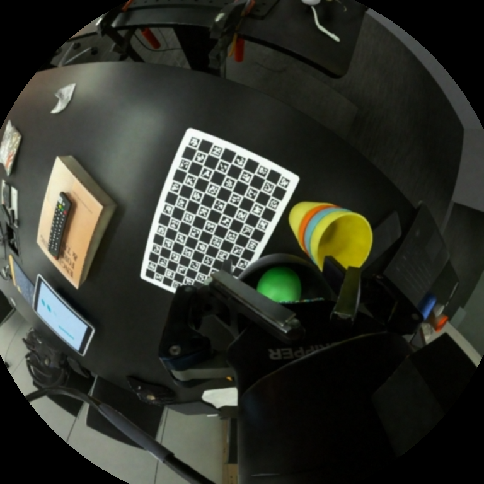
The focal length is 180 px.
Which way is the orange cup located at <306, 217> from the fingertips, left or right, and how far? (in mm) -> Right: 48 mm.
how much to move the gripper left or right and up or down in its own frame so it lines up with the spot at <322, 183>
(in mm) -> Right: 111 mm; up: 75 mm.
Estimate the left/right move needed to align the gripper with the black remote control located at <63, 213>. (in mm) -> Left: 378 mm.
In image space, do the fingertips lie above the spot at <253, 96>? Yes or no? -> No.
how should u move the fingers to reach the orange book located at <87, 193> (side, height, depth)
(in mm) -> Left: 306 mm; up: 77 mm; forward: 101 mm.
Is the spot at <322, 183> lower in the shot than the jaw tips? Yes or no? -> No.
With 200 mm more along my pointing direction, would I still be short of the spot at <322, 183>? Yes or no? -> No.
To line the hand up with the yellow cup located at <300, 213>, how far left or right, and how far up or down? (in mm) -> Right: 49 mm; up: 32 mm.
